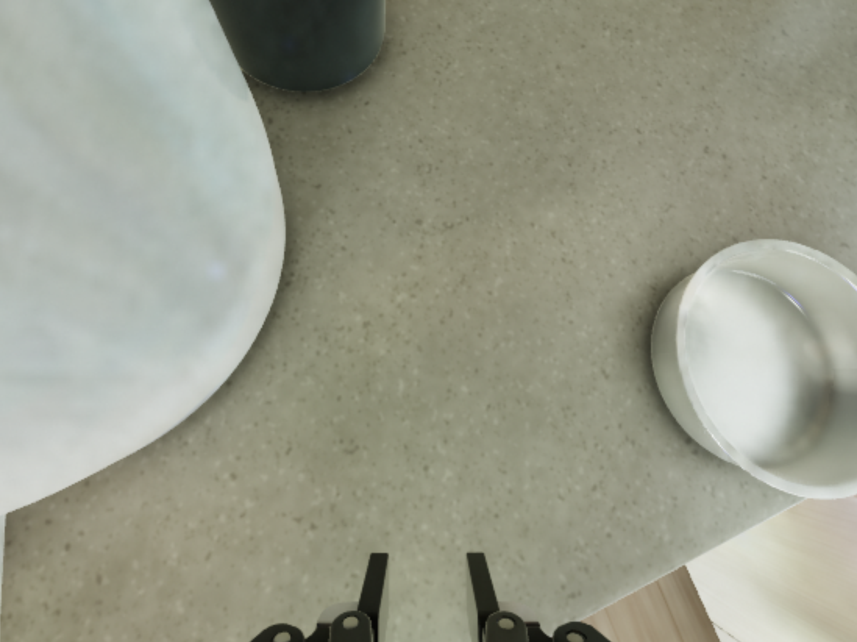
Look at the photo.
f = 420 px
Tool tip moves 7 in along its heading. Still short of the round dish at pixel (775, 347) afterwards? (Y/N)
N
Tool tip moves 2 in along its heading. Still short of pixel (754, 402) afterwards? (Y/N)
Y
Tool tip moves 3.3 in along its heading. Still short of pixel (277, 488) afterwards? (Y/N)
N
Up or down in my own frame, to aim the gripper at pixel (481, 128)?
up
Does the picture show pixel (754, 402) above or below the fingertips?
above
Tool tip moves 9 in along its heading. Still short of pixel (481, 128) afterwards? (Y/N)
N
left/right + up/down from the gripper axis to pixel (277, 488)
7.9 cm to the left, 1.3 cm up
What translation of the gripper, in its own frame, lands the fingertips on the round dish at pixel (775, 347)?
22.4 cm to the right, 8.5 cm up, 9.4 cm forward
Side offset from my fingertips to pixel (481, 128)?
3.9 cm to the right
